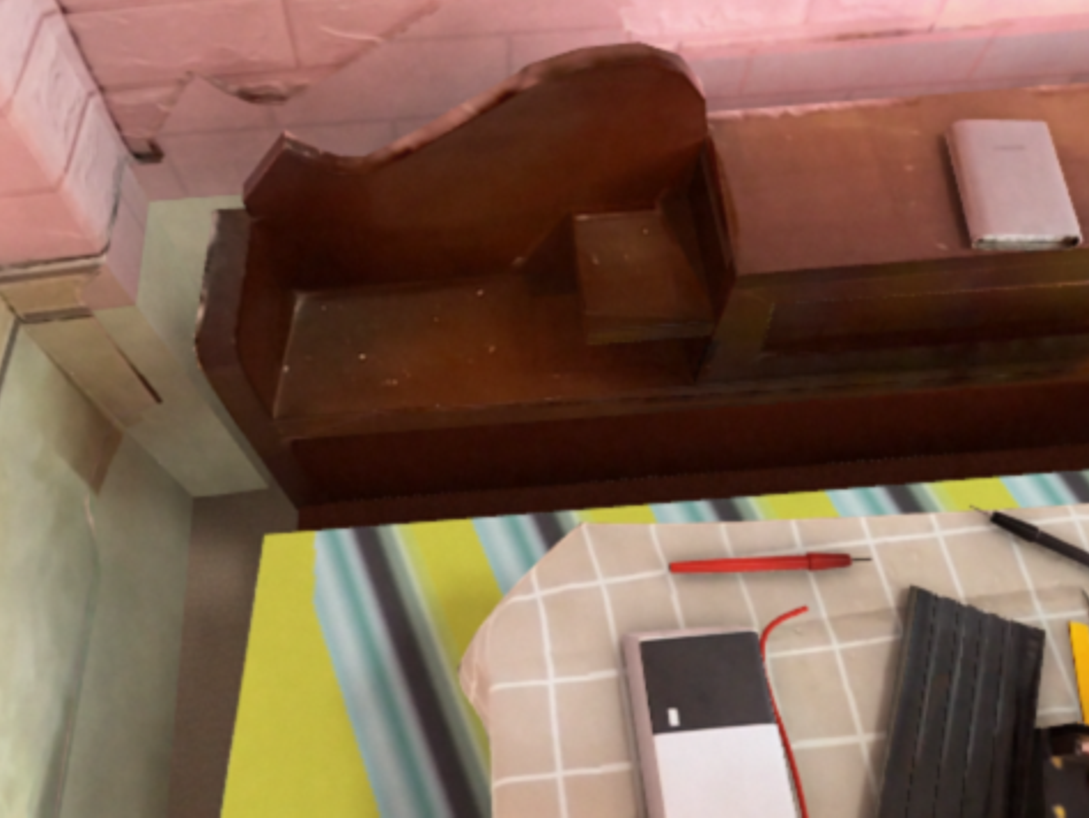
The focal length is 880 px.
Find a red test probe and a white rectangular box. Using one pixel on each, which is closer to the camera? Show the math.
Red test probe: pixel (796, 564), depth ≈ 47.9 cm
White rectangular box: pixel (736, 734), depth ≈ 42.4 cm
Depths: 42.4 < 47.9
Closer: white rectangular box
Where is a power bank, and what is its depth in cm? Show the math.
Pixel: (1005, 164)
Edge pixels: (960, 198), (1061, 173)
Span in the image = √((1061 - 960)² + (198 - 173)²) = 104 px
Physical span ≈ 6.6 cm
Distance = focal length · physical span / span in the image = 880 · 6.6 / 104 = 55.8 cm
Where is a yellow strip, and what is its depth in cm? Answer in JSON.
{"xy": [1085, 683], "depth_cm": 45.6}
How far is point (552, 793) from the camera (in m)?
0.44
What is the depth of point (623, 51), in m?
0.56
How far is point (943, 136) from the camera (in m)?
0.62
